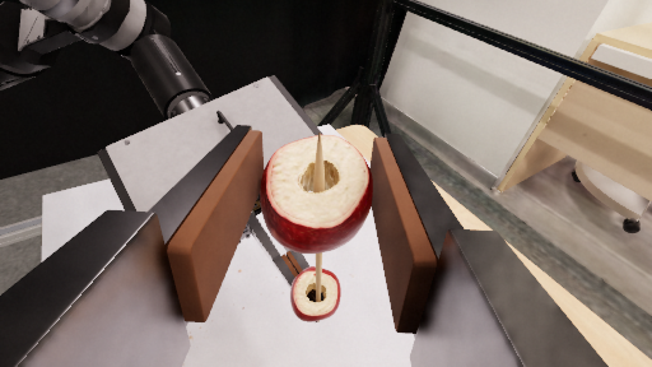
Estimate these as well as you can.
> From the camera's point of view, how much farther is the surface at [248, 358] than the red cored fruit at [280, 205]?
24.8 centimeters.
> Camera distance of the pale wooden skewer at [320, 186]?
7.2 centimeters.
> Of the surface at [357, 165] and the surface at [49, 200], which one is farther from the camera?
The surface at [49, 200].
